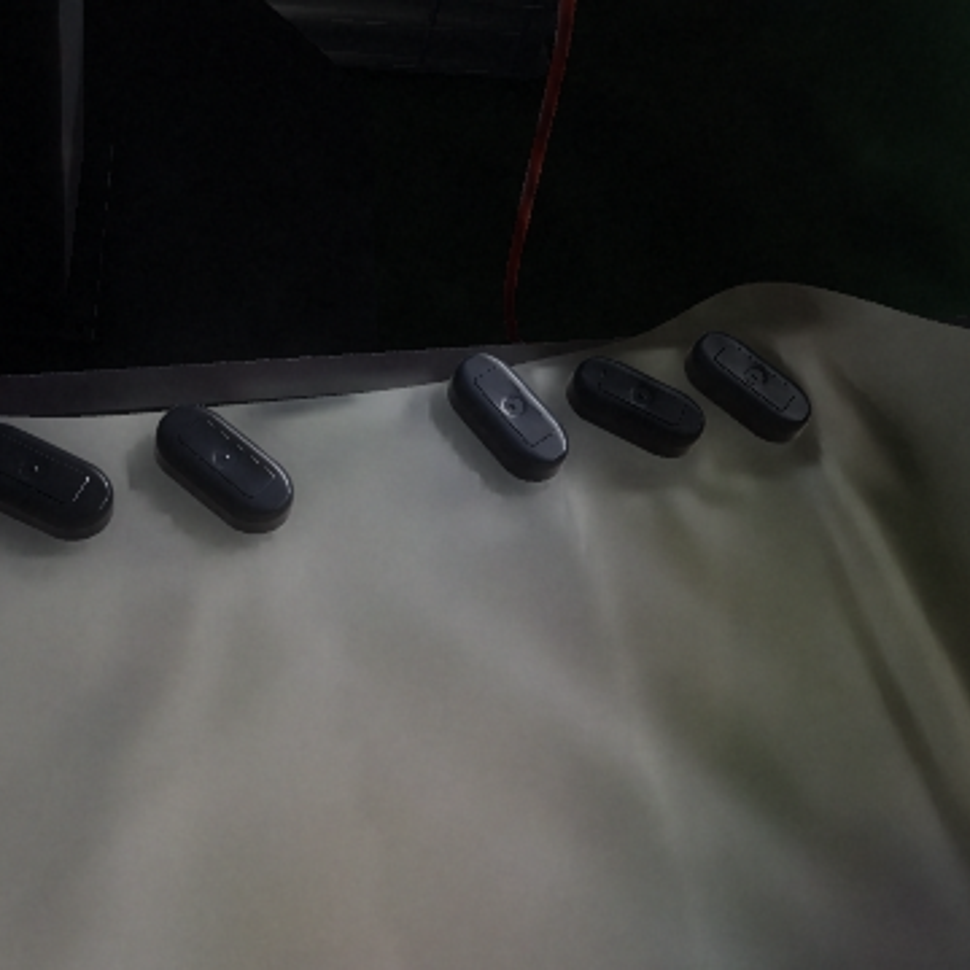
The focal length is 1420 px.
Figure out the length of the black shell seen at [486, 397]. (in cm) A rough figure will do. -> Approximately 6 cm.
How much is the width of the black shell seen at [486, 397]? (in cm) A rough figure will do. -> Approximately 3 cm.
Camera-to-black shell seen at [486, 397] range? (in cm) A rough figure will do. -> Approximately 54 cm.
